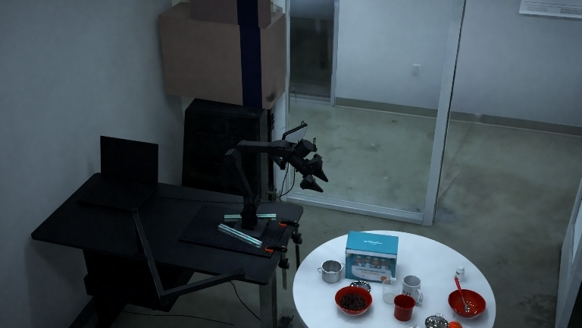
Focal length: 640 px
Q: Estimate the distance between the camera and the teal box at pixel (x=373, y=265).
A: Approximately 2.92 m.
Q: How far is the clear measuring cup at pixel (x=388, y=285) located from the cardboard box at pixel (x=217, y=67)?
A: Approximately 1.87 m.
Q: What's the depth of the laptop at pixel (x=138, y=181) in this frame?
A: Approximately 3.40 m.
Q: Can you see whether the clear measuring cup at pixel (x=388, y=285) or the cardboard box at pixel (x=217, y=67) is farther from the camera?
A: The cardboard box.
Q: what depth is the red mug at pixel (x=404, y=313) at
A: Approximately 2.72 m.
